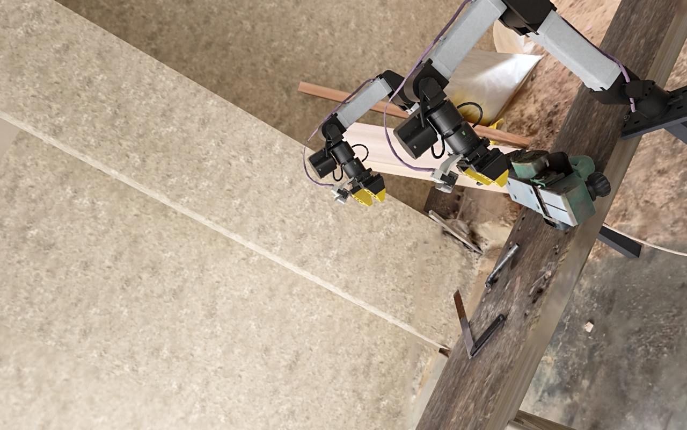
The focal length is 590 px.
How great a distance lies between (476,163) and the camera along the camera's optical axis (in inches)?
45.03

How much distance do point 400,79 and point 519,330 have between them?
2.557ft

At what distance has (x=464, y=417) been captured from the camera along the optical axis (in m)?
1.337

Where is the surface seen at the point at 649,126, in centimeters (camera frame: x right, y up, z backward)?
(65.1, 18.8, -125.8)

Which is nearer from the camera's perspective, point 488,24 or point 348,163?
point 488,24

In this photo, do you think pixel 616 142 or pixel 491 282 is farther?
pixel 491 282

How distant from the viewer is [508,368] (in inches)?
50.60

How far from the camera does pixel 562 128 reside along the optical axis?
1.599 metres

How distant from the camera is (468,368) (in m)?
1.422

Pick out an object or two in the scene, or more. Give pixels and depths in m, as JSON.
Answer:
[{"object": "try square", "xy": [492, 327], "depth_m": 1.400}]

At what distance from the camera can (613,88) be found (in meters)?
1.184

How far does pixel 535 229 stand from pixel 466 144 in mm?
426

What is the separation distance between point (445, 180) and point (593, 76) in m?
0.366

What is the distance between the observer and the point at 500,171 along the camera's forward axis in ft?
3.746

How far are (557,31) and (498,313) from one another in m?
0.654

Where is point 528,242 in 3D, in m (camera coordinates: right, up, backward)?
(0.459, -0.067, -1.467)

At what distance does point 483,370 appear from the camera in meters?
1.362

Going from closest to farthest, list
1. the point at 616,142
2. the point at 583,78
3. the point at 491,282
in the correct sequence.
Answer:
the point at 583,78
the point at 616,142
the point at 491,282
